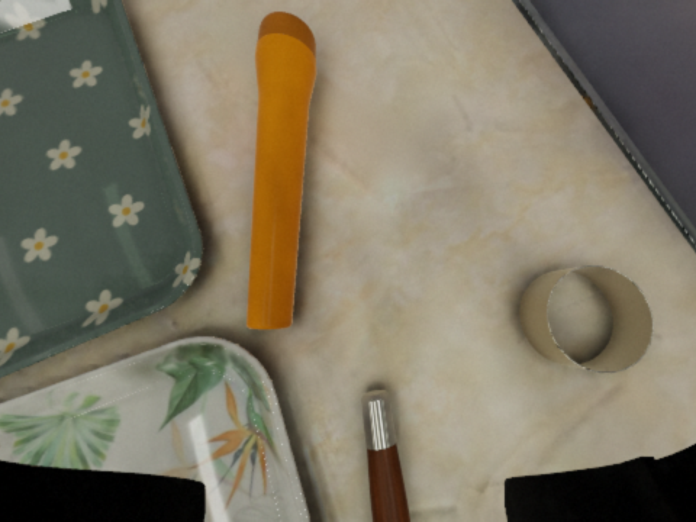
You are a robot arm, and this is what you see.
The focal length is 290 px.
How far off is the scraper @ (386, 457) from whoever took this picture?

around 7.2 inches

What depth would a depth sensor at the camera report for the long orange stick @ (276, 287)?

around 8.0 inches

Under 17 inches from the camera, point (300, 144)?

yes

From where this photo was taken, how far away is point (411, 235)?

around 8.8 inches

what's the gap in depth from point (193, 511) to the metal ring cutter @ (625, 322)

around 3.2 inches

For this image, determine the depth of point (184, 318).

around 9.4 inches

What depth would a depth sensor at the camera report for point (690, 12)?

around 7.1 inches

